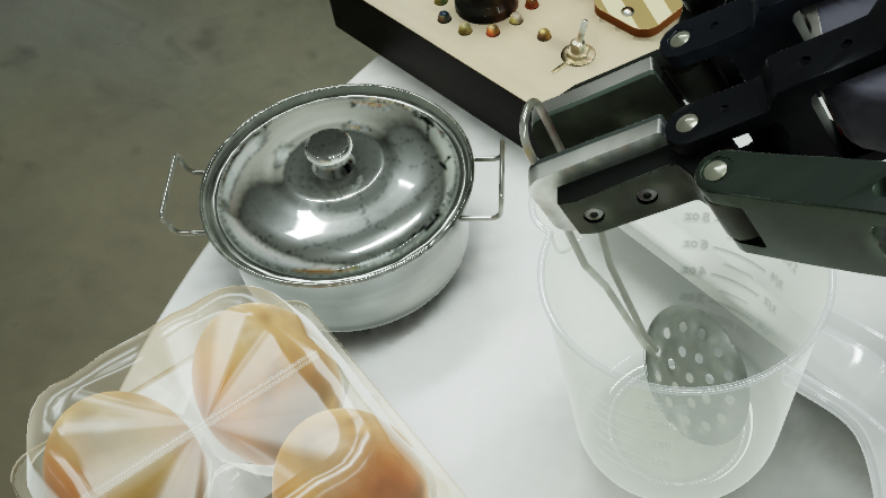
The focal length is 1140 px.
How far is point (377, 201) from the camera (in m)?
0.397
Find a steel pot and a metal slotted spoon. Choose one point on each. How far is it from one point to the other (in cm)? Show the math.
Steel pot: pixel (367, 303), depth ≈ 40.0 cm
Metal slotted spoon: pixel (735, 361), depth ≈ 38.1 cm
Difference in the image plane ≈ 12.7 cm
Depth difference = 40.0 − 38.1 = 1.9 cm
Straight-line distance = √(difference in the image plane² + depth difference²) = √(12.7² + 1.9²) = 12.8 cm
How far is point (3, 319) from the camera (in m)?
1.368
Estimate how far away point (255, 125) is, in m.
0.435
